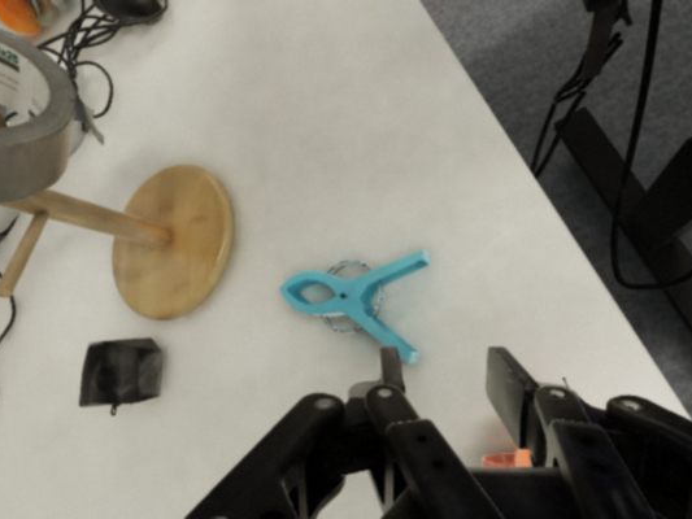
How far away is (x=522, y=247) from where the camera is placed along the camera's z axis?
0.281m

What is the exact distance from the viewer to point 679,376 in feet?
2.628

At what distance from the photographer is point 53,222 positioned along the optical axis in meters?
0.529

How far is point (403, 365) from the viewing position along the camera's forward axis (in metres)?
0.301

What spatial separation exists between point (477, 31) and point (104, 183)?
1.061 m

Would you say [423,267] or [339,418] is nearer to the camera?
[339,418]

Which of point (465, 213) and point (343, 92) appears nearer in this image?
point (465, 213)

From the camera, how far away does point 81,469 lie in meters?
0.423

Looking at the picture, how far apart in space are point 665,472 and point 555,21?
1232mm

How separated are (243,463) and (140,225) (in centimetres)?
33.9

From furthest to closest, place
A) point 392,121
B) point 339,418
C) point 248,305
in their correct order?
point 248,305, point 392,121, point 339,418

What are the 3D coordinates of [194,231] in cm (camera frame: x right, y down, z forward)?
(-14.8, -2.7, 39.8)

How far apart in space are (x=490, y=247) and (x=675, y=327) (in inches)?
31.00

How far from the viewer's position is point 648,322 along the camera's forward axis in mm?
839

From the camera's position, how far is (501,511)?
82 millimetres

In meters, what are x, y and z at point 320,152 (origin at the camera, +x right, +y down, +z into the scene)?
(-0.023, -0.098, 0.370)

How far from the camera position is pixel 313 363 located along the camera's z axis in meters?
0.332
